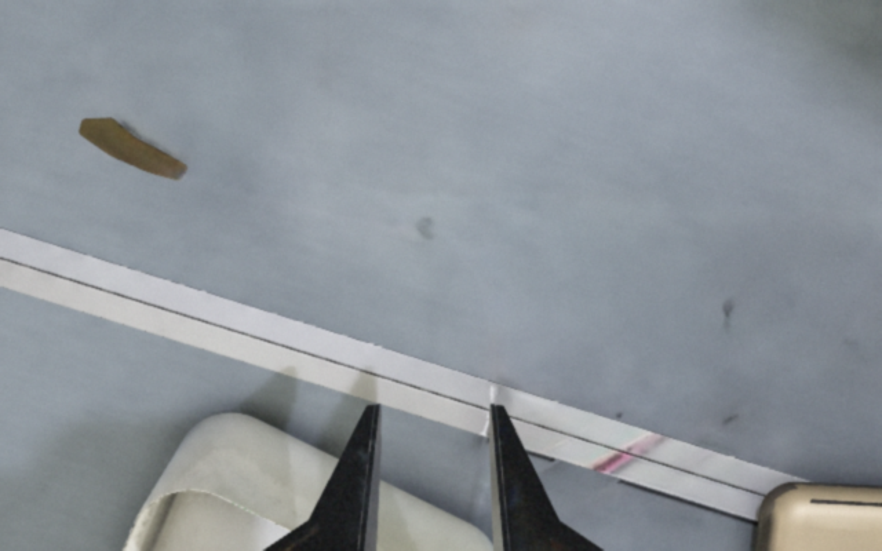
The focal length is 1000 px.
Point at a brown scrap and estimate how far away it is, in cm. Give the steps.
Pixel: (119, 139)
Edges: (84, 119), (180, 180)
Size in the image = √((180 − 84)² + (180 − 119)²) = 114 px
True size ≈ 2.5 cm
Depth = focal length × true size ÷ size in the image = 1000 × 2.5 ÷ 114 = 21.9 cm
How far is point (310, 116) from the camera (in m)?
0.22
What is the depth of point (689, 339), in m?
0.23
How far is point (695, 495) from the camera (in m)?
0.24
